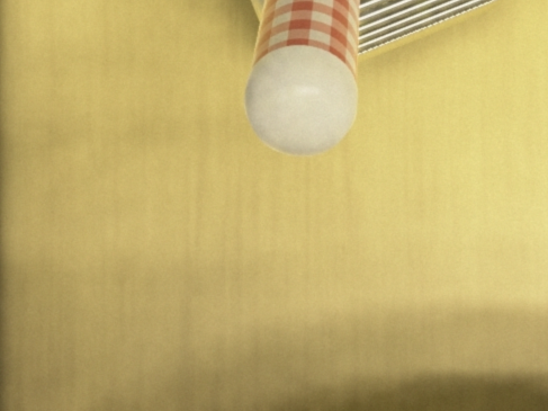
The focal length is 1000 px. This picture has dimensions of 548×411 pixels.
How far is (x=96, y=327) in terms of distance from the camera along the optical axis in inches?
11.15

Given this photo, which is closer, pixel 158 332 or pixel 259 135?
pixel 259 135

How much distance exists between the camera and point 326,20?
138mm

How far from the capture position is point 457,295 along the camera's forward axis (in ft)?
0.917

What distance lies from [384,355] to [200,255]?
0.058 m

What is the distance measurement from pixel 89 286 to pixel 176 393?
3.8cm

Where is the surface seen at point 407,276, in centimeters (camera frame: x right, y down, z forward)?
(3.8, 2.0, 28.0)

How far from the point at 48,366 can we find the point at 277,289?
2.63 inches

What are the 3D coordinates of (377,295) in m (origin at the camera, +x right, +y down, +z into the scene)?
(0.029, 0.025, 0.280)

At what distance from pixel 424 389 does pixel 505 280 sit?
1.49 inches

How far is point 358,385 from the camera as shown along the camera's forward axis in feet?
0.916

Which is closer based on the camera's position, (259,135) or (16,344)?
(259,135)

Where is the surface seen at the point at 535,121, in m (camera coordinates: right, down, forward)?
(0.074, -0.024, 0.281)

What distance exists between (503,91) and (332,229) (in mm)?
62

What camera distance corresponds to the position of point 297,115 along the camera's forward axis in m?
0.130

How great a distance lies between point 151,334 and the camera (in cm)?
28.2

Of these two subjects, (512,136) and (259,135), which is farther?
(512,136)

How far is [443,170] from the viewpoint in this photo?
28.2 centimetres

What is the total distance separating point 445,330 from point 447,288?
1.2 centimetres

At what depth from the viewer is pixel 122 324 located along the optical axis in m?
0.283

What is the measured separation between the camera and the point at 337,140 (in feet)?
0.441
